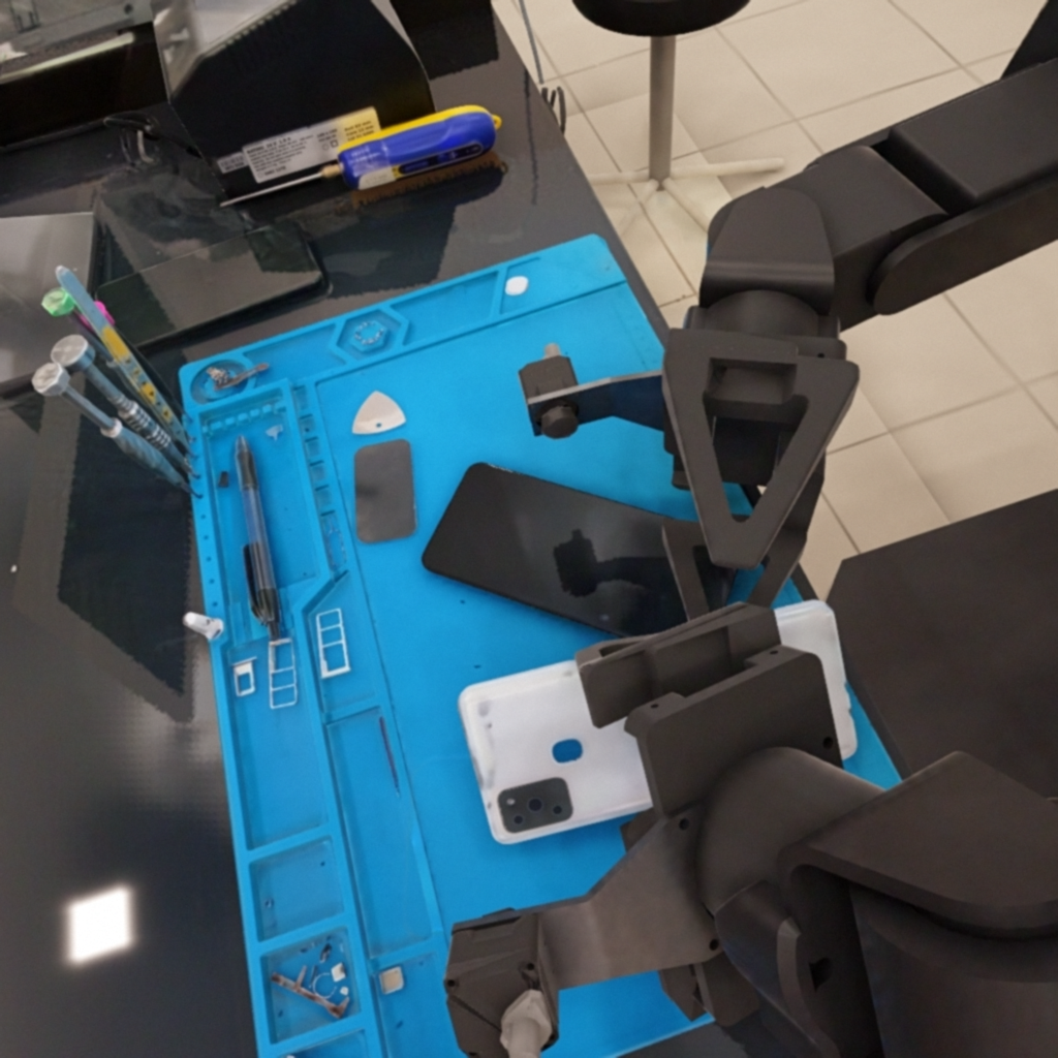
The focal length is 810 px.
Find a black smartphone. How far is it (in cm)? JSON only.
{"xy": [235, 267], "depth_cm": 58.4}
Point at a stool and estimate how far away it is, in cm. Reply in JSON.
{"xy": [661, 22], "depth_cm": 121.0}
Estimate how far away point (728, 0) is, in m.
1.208
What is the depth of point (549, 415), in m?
0.365
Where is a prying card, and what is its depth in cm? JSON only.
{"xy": [386, 514], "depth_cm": 47.2}
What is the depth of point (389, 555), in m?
0.460
